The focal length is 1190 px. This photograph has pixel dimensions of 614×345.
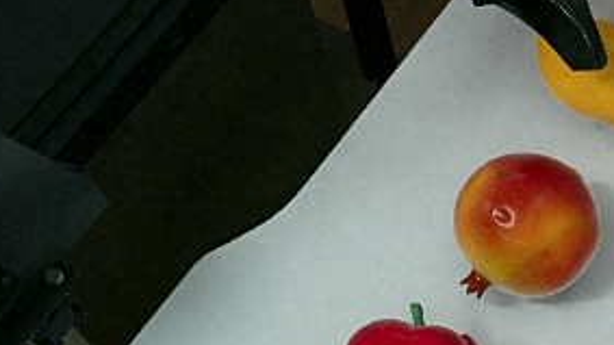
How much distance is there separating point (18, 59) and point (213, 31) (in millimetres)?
336

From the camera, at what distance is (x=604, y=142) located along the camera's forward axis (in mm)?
702

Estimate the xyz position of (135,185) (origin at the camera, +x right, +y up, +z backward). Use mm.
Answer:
(-158, -12, -1113)

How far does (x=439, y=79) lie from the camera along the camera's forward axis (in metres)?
0.754

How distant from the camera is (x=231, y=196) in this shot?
49.53 inches

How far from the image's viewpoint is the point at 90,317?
3.737ft

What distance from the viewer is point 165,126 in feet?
3.657

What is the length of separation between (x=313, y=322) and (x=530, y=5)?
21.5 cm

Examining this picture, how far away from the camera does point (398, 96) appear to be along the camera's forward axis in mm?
753

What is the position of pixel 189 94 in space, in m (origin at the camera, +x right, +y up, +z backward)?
(-0.109, 0.073, -1.124)

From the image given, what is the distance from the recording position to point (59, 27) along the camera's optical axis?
0.813m

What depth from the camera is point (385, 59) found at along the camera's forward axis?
54.13 inches
